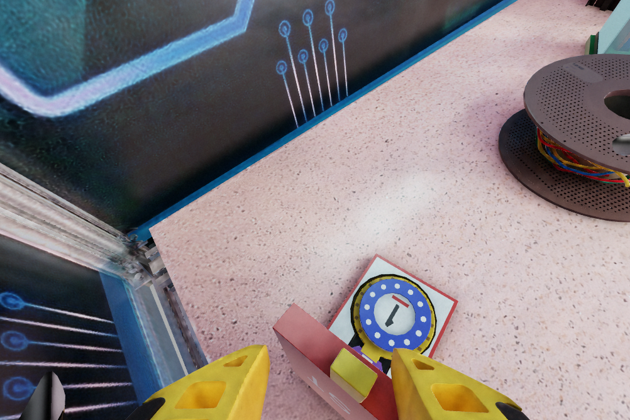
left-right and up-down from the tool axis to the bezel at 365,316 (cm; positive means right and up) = (3.3, -7.7)
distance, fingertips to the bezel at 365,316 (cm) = 12.9
